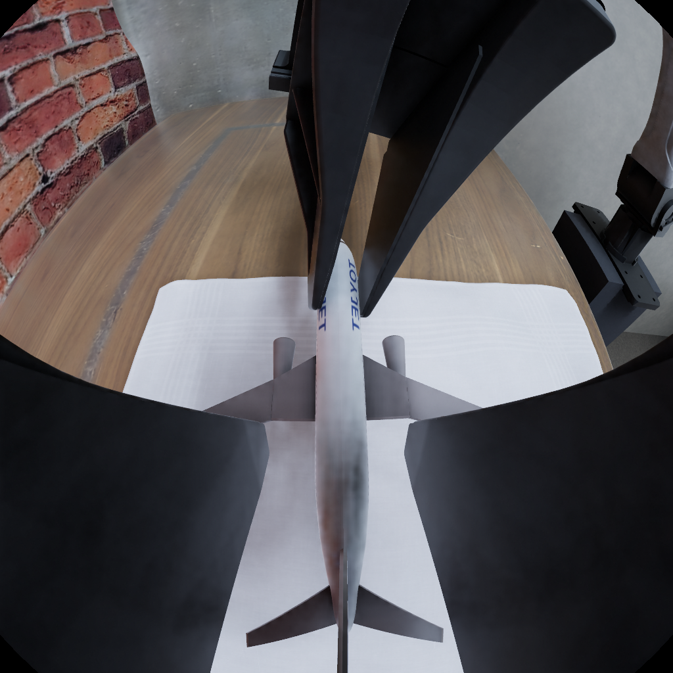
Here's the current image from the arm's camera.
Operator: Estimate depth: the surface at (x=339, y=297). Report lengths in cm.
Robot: 10.2
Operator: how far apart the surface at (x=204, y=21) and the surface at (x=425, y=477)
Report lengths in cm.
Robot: 87.9
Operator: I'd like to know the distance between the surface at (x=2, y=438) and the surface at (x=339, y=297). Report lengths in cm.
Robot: 9.6
